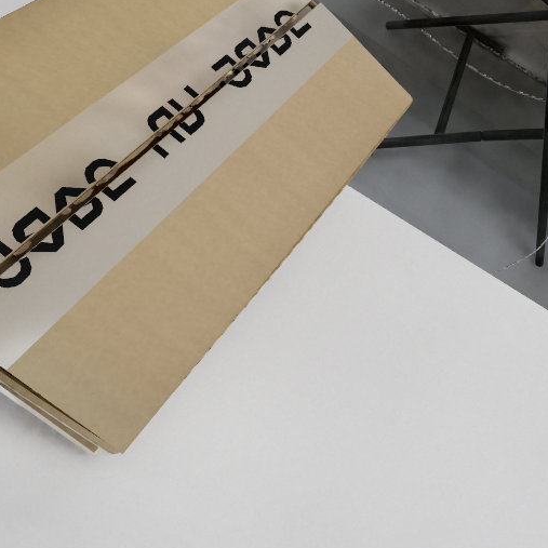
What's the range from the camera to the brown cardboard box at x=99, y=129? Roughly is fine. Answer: approximately 22 cm
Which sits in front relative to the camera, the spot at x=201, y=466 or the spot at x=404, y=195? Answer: the spot at x=201, y=466
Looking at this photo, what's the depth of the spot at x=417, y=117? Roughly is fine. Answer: approximately 149 cm
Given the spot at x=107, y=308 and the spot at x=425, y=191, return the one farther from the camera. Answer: the spot at x=425, y=191
